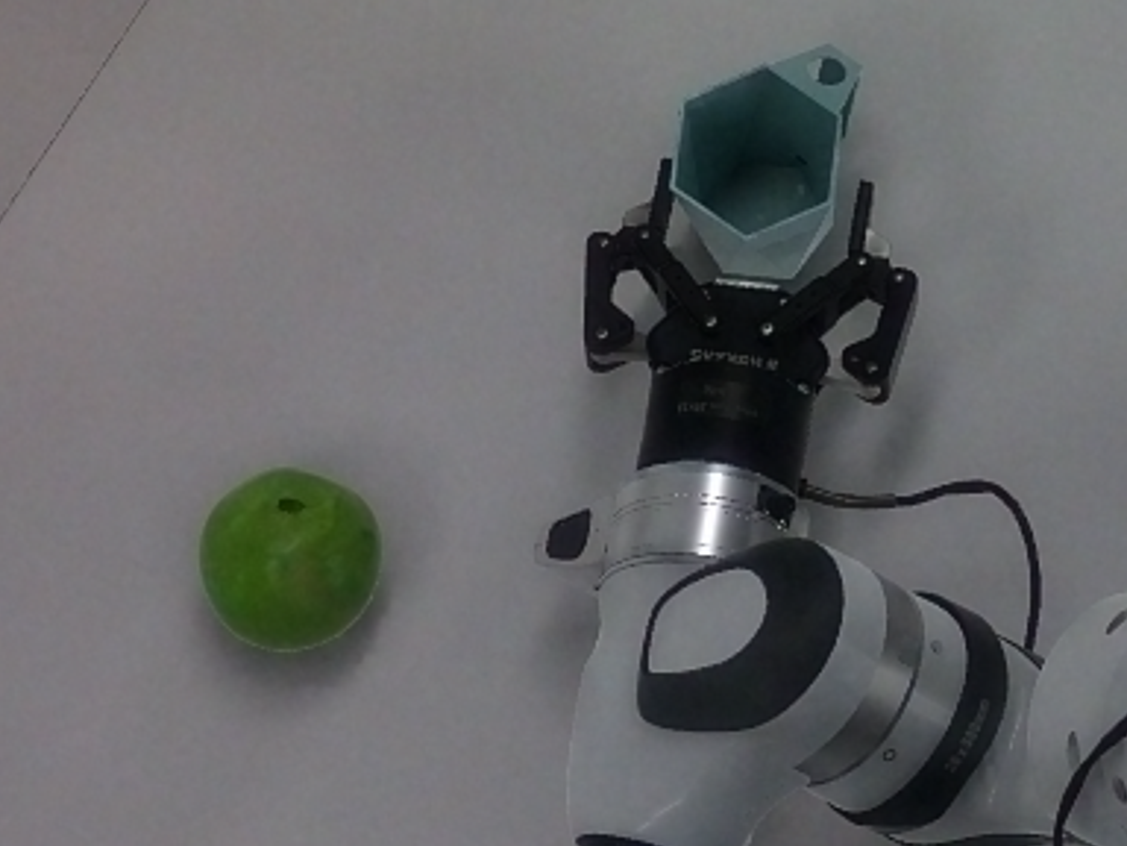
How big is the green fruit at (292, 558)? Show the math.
True span ~ 8.4 cm
Opposite edges: (292, 467), (292, 651)
Span in pixels = 651 - 467 = 184 px
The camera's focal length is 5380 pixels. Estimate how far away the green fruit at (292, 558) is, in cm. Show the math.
Distance = focal length * true span / span in pixels = 5380 * 8.4 / 184 = 245.6 cm
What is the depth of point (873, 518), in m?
2.523
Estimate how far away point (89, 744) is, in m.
2.493
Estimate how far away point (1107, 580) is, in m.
2.511
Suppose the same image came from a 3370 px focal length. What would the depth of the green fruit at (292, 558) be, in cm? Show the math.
Distance = focal length * true span / span in pixels = 3370 * 8.4 / 184 = 153.8 cm
